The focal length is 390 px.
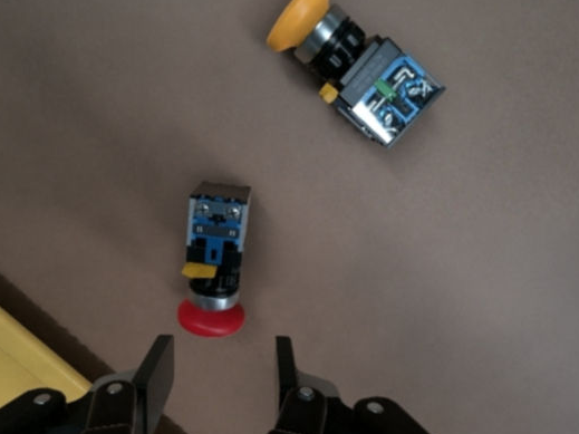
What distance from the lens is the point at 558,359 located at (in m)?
0.264

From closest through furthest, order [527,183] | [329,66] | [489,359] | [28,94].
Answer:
[329,66], [28,94], [527,183], [489,359]

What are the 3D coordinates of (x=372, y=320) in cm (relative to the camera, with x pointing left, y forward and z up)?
(-5.0, 25.1, -6.4)

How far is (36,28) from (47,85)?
0.029 meters

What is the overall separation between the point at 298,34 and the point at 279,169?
0.240 ft

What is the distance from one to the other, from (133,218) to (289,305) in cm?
10.9

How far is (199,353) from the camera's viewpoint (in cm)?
25.2

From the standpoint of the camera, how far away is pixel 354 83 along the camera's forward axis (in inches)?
7.07

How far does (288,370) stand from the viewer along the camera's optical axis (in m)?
0.131

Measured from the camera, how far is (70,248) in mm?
228

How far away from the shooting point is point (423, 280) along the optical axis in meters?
0.244

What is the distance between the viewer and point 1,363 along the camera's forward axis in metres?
0.245

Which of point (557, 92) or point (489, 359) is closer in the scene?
point (557, 92)

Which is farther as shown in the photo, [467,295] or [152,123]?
[467,295]

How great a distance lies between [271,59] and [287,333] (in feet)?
0.535

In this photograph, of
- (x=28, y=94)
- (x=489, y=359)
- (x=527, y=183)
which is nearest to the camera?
(x=28, y=94)

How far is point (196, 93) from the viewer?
207mm

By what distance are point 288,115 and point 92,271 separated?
152mm

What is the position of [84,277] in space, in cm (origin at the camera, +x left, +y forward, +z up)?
(12.8, 23.4, -3.7)

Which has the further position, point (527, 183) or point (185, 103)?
point (527, 183)

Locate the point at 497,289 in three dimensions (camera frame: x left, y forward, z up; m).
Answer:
(-0.123, 0.248, -0.043)

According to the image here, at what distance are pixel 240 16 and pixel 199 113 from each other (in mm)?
54

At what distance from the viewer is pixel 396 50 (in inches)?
6.97
